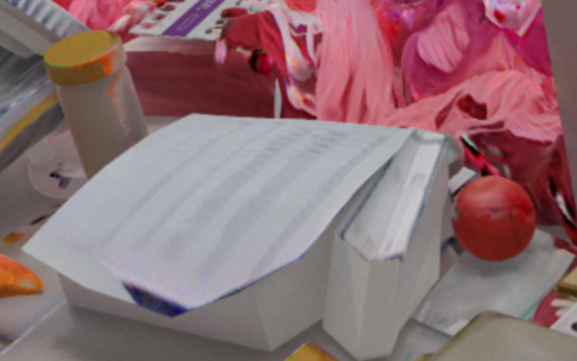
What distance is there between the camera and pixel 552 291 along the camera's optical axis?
1.121m

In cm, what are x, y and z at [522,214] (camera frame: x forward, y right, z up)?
(115.1, 14.0, -2.1)

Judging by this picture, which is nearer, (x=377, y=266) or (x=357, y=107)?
(x=377, y=266)

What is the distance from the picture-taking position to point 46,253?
3.975ft

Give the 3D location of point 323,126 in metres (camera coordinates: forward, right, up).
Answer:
(1.235, 0.023, 0.035)

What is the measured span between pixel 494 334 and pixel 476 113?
25.1 centimetres

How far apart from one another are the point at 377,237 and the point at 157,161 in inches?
7.83

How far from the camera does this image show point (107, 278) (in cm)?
116.4

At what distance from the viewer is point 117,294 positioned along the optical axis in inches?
45.35

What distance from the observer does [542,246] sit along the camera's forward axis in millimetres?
1178

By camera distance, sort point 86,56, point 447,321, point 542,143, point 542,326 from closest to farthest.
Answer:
point 542,326
point 447,321
point 542,143
point 86,56

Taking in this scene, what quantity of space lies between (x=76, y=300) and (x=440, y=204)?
0.259 m

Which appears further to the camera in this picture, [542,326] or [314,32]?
[314,32]

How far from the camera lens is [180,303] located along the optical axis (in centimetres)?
112.7

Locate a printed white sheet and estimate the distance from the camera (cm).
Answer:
(227, 234), 115.3 cm

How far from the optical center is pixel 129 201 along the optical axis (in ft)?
4.009

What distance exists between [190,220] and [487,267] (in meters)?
0.184

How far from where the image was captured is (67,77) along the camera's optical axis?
4.232ft
